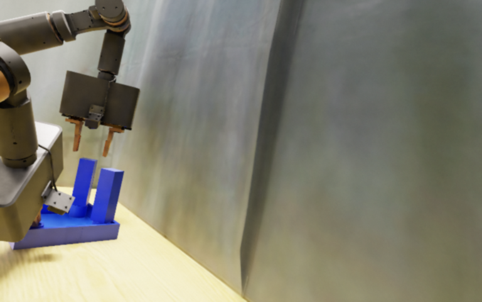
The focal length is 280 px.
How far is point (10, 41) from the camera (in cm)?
51.8
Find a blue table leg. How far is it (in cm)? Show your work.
Pixel: (82, 186)
Opposite edges: (78, 205), (88, 158)
Span in the image = √((88 - 78)² + (205 - 158)²) = 48 px
Real span ≈ 10.1 cm
Distance = focal length × real span / span in the image = 280 × 10.1 / 48 = 58.9 cm
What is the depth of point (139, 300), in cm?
36.5
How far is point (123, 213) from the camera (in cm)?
71.4
